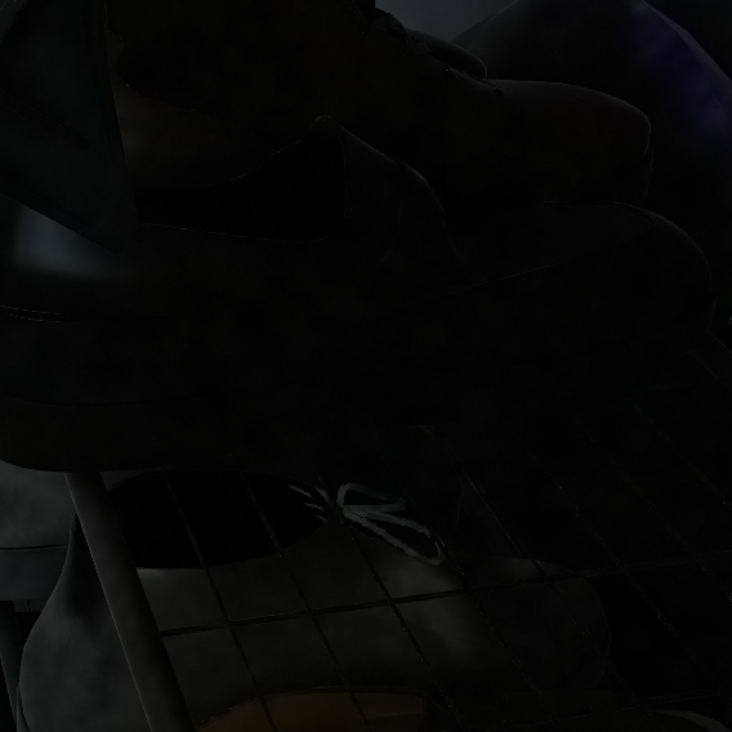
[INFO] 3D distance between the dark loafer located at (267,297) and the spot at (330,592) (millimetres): 187
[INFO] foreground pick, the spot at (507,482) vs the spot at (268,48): spot at (268,48)
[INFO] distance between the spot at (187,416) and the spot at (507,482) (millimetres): 521
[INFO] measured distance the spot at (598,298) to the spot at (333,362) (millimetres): 115
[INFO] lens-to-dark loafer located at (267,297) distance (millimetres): 630
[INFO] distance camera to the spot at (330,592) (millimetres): 772
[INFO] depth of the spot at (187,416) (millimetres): 636
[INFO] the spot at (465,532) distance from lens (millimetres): 1193
